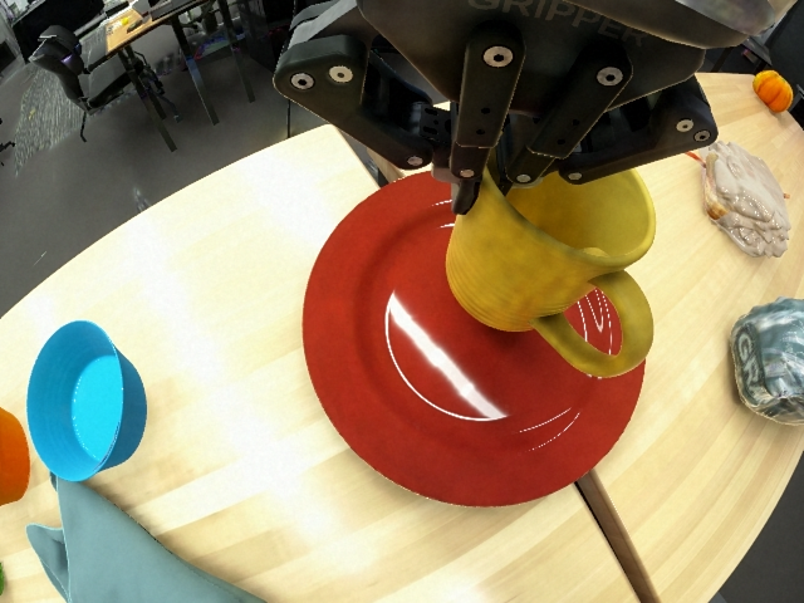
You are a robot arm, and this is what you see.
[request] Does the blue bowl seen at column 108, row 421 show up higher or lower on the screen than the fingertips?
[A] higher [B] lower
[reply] [B] lower
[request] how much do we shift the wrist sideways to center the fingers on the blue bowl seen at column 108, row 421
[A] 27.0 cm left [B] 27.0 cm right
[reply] [A] 27.0 cm left
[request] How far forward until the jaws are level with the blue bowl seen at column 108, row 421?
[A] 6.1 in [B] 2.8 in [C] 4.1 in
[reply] [B] 2.8 in
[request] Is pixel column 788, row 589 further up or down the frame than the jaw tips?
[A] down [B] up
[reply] [A] down
